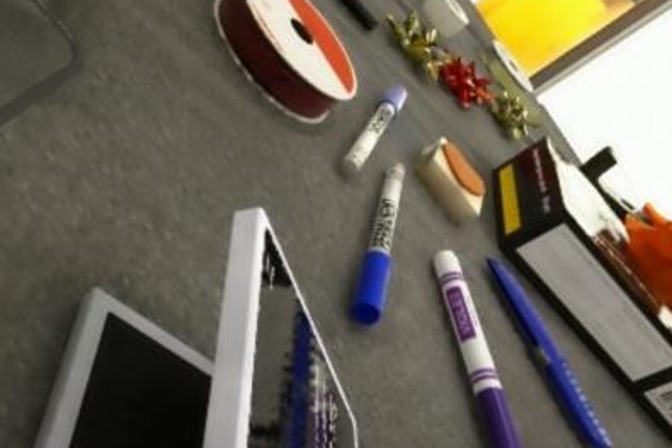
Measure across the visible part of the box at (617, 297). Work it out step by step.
Actual size ≈ 7.1 cm
Edges: (575, 335), (643, 275)
Apparent size = √((643 − 575)² + (335 − 275)²) = 91 px
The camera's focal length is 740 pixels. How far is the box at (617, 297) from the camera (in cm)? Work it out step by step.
Depth = focal length × actual size ÷ apparent size = 740 × 7.1 ÷ 91 = 57.7 cm
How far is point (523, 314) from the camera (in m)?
0.50
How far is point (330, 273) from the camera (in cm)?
36.1
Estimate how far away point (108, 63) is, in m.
0.32
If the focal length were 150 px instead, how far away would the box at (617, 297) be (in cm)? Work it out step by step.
Depth = focal length × actual size ÷ apparent size = 150 × 7.1 ÷ 91 = 11.7 cm
